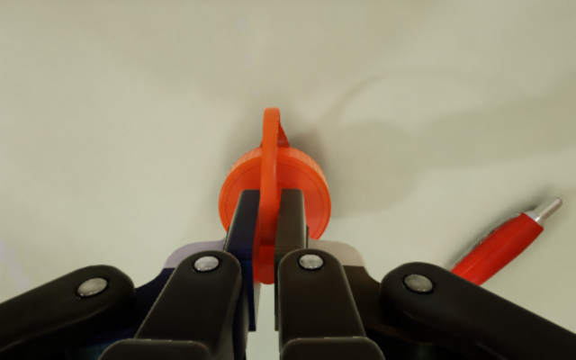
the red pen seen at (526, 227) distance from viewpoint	14.3 cm.
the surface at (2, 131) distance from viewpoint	13.8 cm.
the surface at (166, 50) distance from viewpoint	12.7 cm.
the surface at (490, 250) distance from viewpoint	14.9 cm.
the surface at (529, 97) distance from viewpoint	13.5 cm.
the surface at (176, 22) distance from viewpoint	12.4 cm.
